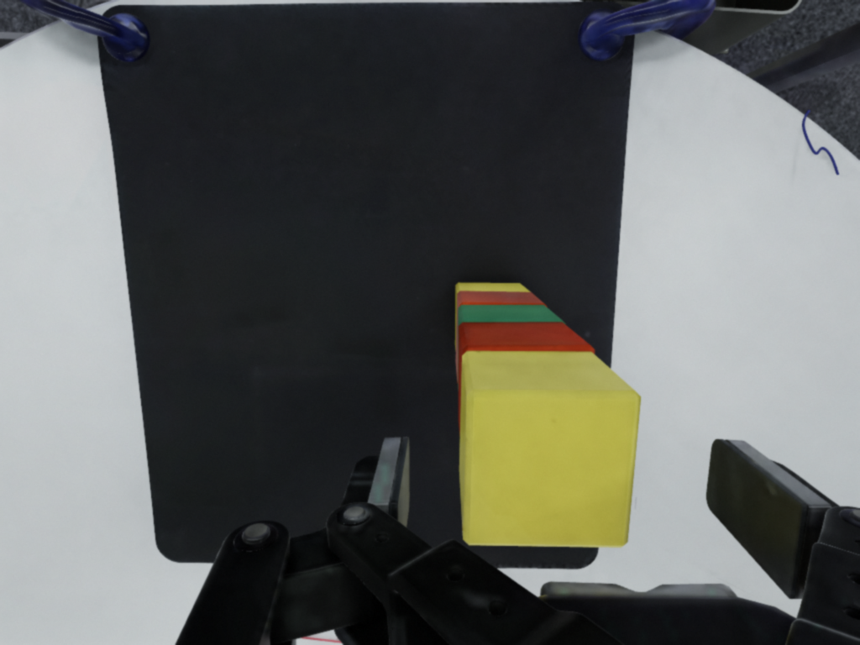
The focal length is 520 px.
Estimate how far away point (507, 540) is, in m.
0.157
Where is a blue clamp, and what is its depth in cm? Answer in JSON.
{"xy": [129, 39], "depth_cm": 35.3}
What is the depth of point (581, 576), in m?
0.441
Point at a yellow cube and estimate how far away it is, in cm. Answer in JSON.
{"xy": [568, 474], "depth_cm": 15.2}
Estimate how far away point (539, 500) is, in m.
0.154
